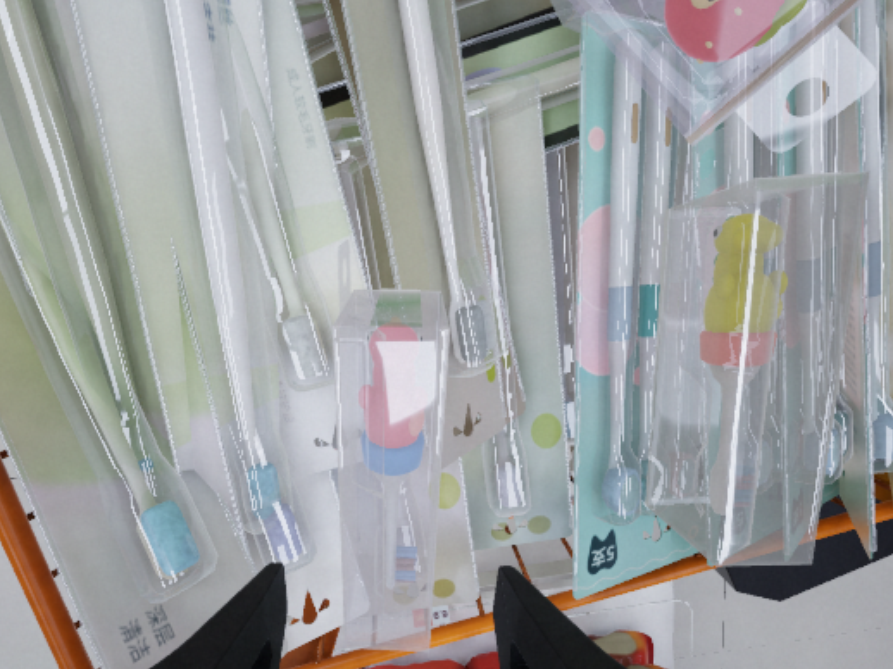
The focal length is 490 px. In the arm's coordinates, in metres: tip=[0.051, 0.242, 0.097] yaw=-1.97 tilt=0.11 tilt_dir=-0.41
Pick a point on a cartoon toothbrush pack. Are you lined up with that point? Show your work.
Cartoon toothbrush pack: at (714, 488)
Going straight down, the gripper lands at: (390, 486)
Offset right in the image ≈ 0.108 m
Offset up in the image ≈ -0.006 m
Image right, in the arm's axes = (cos(yaw), sin(yaw)) = (cos(-1.97), sin(-1.97)) = (-0.389, -0.921)
Image up, in the arm's axes = (-sin(yaw), cos(yaw)) = (0.921, -0.389)
Move = offset right × image right + offset up × image up = 0.108 × (-0.389, -0.921) + (-0.006) × (0.921, -0.389) = (-0.048, -0.097) m
New position = tip + move = (0.051, 0.242) + (-0.048, -0.097) = (0.003, 0.145) m
Distance to move = √((-0.048)² + (-0.097)²) = 0.108 m
Lined up (within 0.02 m)? 0.108 ≥ 0.02, so no
